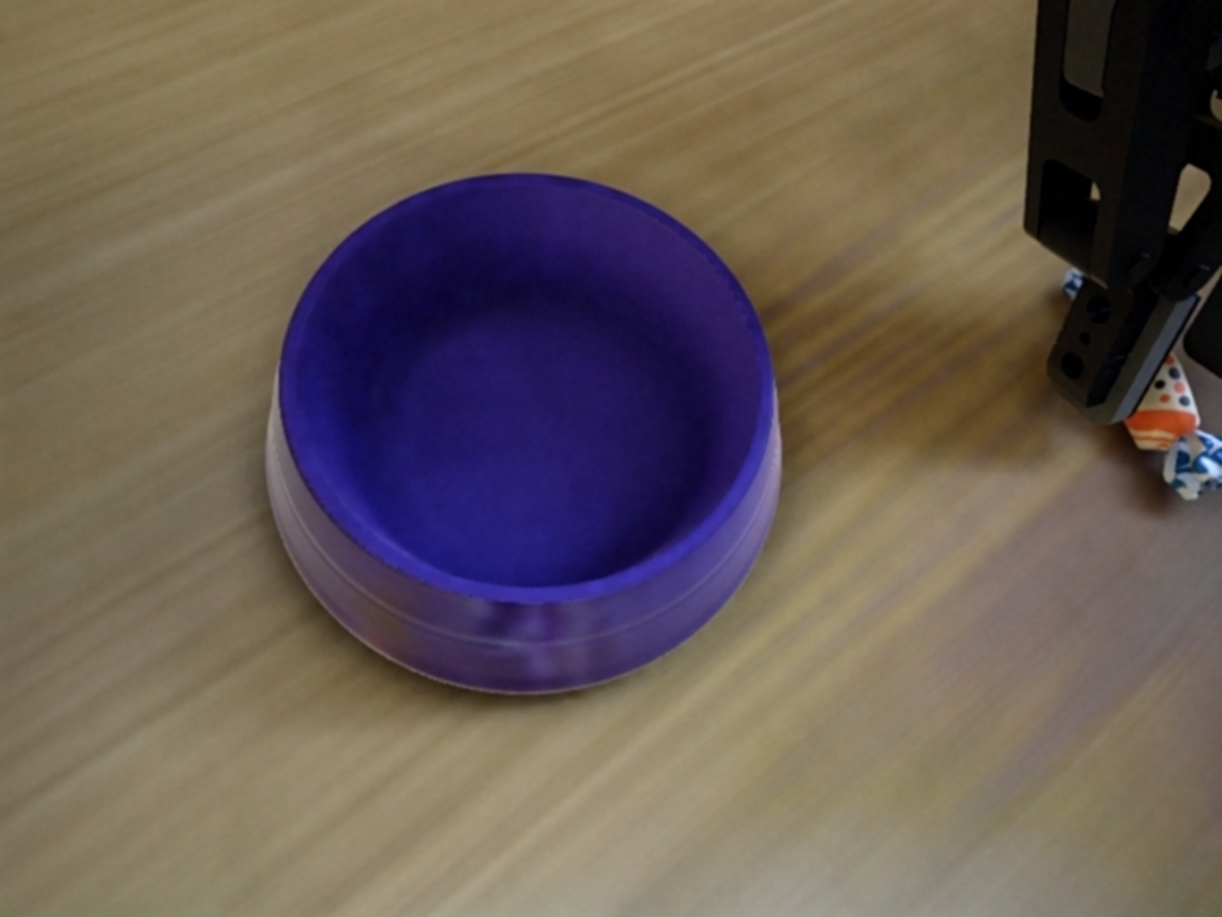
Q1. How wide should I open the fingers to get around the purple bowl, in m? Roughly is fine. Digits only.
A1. 0.10

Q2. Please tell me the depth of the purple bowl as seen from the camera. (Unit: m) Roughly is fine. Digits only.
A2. 0.18

